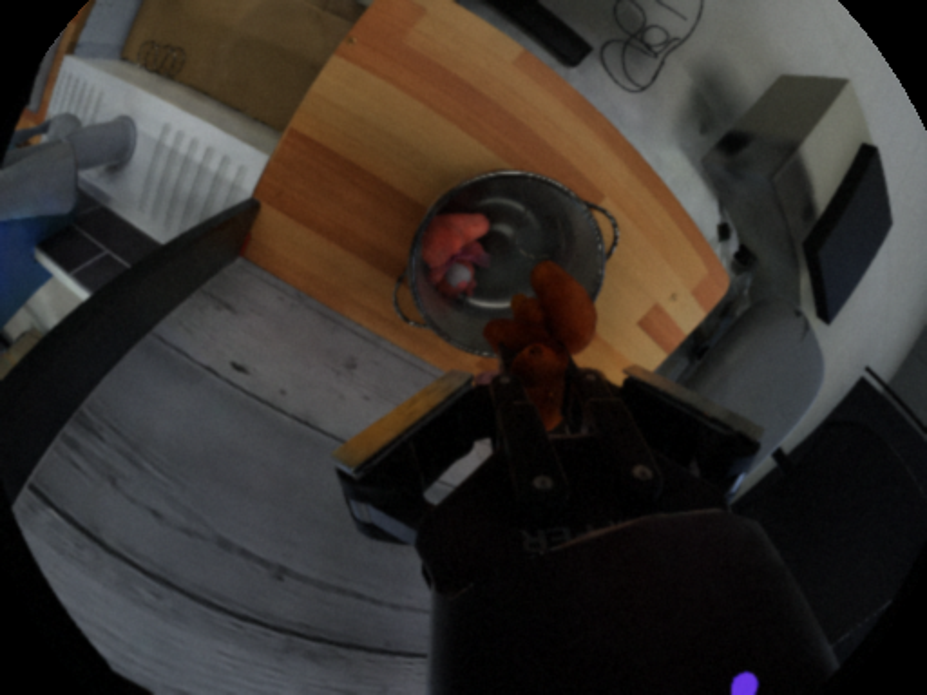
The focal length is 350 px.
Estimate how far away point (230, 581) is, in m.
0.096
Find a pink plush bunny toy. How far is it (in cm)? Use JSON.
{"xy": [458, 232], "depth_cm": 21.6}
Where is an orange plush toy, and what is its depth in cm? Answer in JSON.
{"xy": [531, 330], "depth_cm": 15.8}
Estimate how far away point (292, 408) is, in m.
0.183
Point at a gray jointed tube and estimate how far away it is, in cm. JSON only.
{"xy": [118, 152], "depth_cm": 15.7}
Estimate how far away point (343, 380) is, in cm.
22.6
